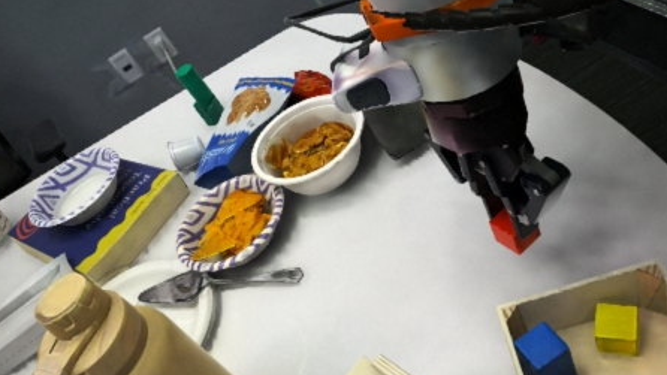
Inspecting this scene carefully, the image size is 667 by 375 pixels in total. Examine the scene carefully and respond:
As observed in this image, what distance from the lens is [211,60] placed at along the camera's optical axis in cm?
222.7

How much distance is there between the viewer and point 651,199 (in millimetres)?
575

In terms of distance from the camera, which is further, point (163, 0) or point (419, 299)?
point (163, 0)

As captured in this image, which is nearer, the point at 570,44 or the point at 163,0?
the point at 570,44

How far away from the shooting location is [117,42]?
207.5cm

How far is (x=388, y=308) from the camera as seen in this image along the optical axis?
0.617 m

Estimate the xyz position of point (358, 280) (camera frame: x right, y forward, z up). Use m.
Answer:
(0.027, 0.657, -0.100)

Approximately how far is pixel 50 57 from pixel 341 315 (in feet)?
5.819

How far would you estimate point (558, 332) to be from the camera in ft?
1.714

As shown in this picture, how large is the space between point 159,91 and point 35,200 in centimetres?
138.8

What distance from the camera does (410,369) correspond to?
56.2cm

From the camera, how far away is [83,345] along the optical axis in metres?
0.402

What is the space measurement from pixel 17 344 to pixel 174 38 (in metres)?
1.550

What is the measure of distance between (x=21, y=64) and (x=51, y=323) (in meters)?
1.882

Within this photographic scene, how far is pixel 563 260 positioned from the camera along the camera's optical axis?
571 millimetres

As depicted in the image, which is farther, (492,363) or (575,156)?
(575,156)

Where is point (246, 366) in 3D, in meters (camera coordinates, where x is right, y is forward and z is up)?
(-0.092, 0.643, -0.188)
